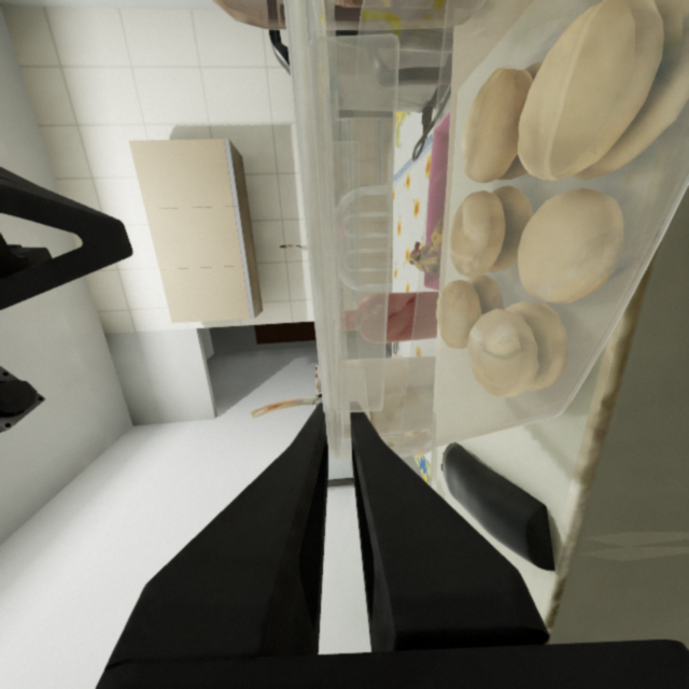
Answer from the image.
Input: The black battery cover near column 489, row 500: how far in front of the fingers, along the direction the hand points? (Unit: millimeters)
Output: 9
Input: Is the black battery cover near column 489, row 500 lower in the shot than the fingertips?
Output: yes
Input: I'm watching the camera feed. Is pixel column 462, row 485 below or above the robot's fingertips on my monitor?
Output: below
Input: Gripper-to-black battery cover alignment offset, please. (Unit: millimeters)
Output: 88 to the right / 79 down
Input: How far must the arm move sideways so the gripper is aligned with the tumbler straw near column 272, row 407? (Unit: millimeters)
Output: 87 to the left
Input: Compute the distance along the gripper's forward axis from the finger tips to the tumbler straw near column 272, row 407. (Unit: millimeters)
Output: 190
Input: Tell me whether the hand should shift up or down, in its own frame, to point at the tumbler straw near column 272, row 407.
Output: down
